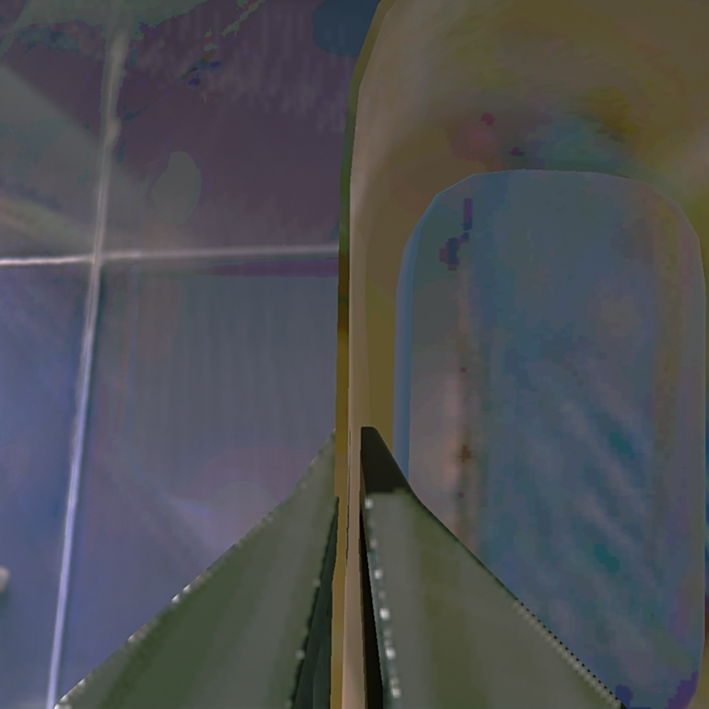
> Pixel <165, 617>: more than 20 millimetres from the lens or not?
yes
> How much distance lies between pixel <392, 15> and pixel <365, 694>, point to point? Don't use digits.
one hundred twelve millimetres
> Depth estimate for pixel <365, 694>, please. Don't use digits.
eighty-nine millimetres
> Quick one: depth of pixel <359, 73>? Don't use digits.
eighty-one millimetres
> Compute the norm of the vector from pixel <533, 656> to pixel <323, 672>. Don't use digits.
fifty-two millimetres
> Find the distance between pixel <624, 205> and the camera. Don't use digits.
one hundred thirty-two millimetres
